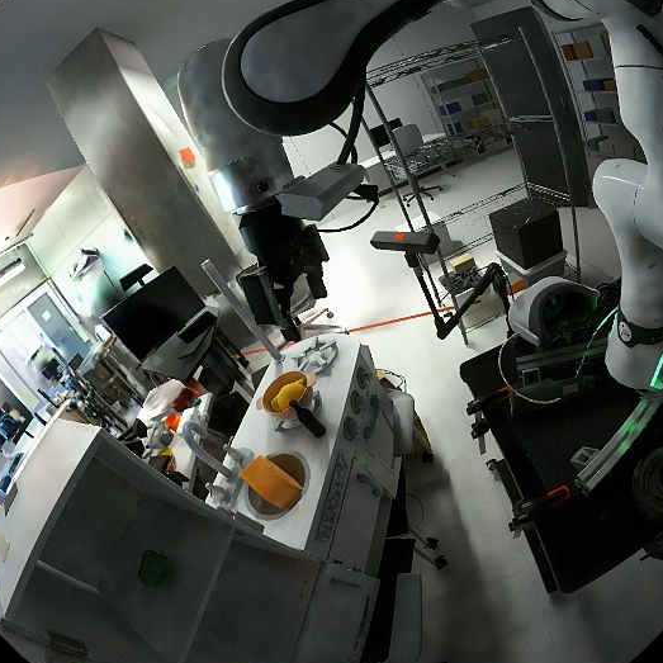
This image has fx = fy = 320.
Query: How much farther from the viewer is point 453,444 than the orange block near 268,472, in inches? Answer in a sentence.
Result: Seen from the camera, point 453,444 lies further off than the orange block near 268,472 by about 32.1 inches.
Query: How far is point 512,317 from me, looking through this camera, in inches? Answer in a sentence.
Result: Along the camera's viewing axis, point 512,317 is 23.9 inches out.
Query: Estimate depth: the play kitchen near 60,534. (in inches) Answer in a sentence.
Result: From where the picture was taken, the play kitchen near 60,534 is about 12.5 inches away.
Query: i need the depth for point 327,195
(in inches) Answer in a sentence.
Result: Measured from the camera, point 327,195 is 9.8 inches away.
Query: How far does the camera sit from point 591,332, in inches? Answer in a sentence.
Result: From the viewpoint of this photo, point 591,332 is 23.8 inches away.
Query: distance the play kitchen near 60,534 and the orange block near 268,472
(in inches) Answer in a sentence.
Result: A straight line from the play kitchen near 60,534 to the orange block near 268,472 would be 16.6 inches long.
